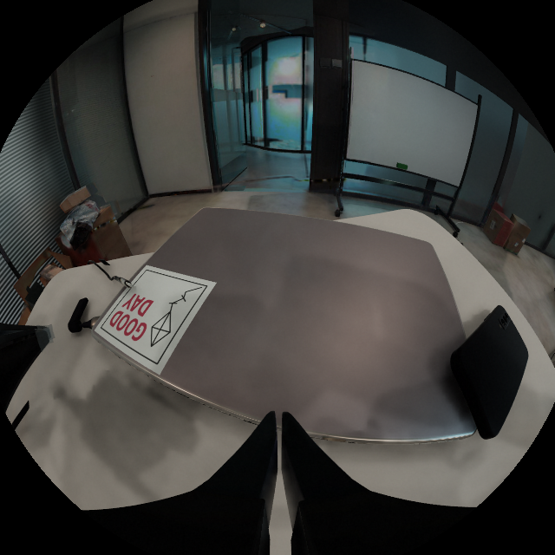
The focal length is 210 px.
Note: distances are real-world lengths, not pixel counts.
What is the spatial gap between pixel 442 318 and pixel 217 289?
0.646ft

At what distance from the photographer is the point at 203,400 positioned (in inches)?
4.13

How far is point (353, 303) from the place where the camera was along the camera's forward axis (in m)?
0.16

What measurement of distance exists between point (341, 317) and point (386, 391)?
63mm

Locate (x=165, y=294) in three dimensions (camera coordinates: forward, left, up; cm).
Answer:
(16.4, 9.8, -1.5)

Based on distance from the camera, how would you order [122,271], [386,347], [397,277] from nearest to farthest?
1. [386,347]
2. [397,277]
3. [122,271]

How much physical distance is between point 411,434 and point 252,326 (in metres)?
0.13

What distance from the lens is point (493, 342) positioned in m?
0.11

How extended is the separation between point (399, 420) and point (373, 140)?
1.92 m

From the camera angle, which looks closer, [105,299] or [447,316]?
[447,316]

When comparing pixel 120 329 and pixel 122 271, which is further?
pixel 122 271

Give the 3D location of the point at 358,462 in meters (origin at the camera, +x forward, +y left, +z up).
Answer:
(0.089, -0.052, -0.118)

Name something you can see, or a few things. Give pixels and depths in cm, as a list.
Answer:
- laptop (293, 299): 16.0 cm
- black phone (484, 378): 8.4 cm

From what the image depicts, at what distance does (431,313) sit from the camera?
0.14 metres

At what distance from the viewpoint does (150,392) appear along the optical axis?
123mm

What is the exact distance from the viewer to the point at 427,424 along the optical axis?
84mm

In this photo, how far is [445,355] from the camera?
0.379 feet

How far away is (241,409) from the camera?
0.335ft
